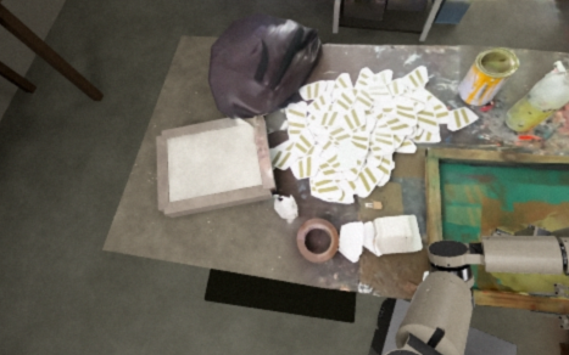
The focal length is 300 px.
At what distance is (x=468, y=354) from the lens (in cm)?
118.9

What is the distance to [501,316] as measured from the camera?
1.467 metres

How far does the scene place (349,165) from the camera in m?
0.921

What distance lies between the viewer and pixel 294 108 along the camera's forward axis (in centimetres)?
102.8

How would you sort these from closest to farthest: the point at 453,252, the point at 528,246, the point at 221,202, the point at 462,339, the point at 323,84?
the point at 462,339 < the point at 528,246 < the point at 453,252 < the point at 221,202 < the point at 323,84

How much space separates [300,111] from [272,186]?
298 mm

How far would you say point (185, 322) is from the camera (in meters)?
1.616

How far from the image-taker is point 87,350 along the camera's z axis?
162.2cm

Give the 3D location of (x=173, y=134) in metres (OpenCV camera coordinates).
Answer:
(-0.363, -0.142, 0.991)

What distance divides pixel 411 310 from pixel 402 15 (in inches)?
85.50

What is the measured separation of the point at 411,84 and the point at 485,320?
50.15 inches

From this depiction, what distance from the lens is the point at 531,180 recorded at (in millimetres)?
861

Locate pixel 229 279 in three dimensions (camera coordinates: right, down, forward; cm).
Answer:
(-22.2, 41.4, 121.3)

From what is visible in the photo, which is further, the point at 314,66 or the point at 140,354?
the point at 140,354

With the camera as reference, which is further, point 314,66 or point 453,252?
point 314,66

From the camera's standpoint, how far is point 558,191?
84.1 centimetres

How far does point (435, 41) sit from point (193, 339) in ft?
7.929
